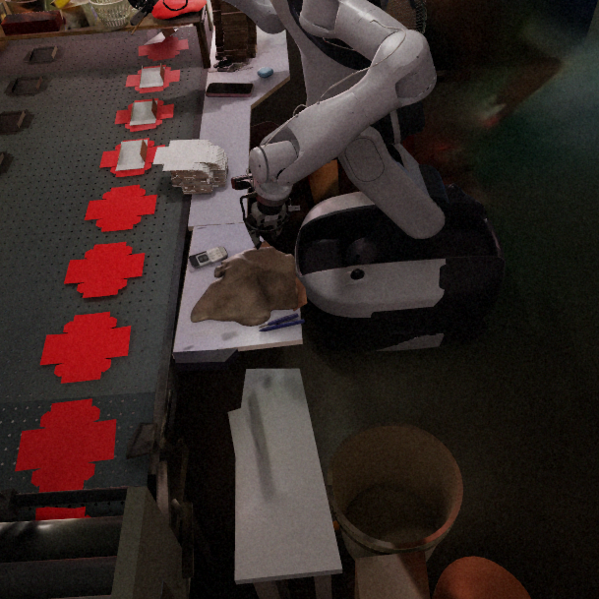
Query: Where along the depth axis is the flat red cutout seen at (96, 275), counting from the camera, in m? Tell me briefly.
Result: Around 1.51 metres.
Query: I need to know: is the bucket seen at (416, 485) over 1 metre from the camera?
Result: yep
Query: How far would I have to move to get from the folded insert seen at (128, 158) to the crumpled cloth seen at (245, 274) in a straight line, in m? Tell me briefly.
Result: Straight line: 0.65 metres.
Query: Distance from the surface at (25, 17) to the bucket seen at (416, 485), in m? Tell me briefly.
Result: 2.02 metres
